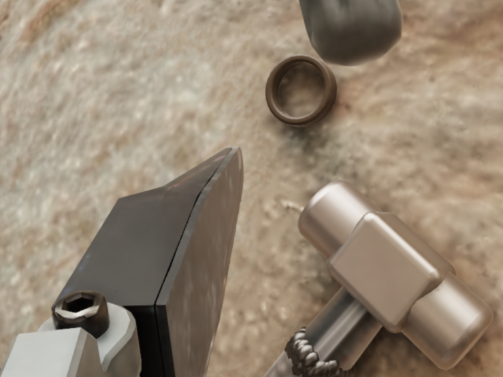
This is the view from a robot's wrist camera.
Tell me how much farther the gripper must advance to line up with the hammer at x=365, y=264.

113mm forward.

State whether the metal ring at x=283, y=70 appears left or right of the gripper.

That's left.

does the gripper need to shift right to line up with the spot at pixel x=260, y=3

nope

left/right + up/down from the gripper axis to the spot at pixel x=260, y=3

You'd move 44mm left and 17mm down.

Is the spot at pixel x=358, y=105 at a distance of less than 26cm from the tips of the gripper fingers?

yep

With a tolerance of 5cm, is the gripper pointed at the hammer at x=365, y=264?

nope

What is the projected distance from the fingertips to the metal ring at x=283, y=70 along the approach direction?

That'd be 189mm.

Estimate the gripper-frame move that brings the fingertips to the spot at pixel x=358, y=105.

You'd move 1mm right, 53mm down and 175mm forward.

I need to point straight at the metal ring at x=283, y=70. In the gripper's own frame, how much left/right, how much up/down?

Go 32mm left and 42mm down.

